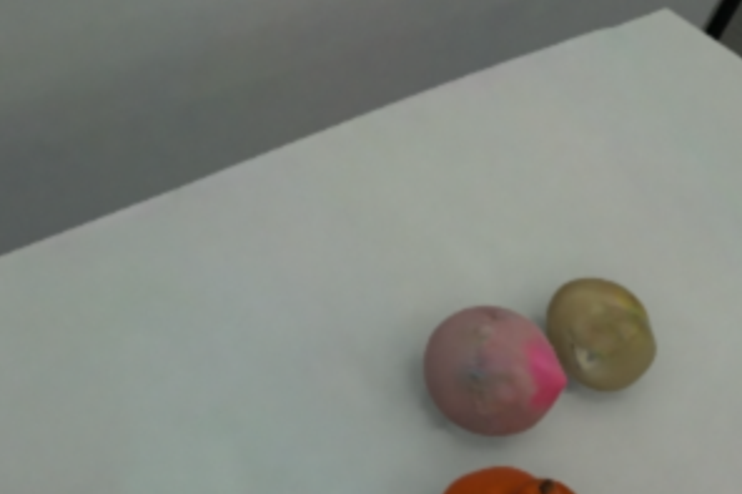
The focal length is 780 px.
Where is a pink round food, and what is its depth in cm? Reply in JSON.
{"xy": [507, 397], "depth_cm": 40.3}
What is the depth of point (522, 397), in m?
0.405
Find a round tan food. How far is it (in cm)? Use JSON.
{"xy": [597, 329], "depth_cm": 44.6}
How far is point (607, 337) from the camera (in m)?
0.444
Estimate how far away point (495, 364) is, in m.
0.405
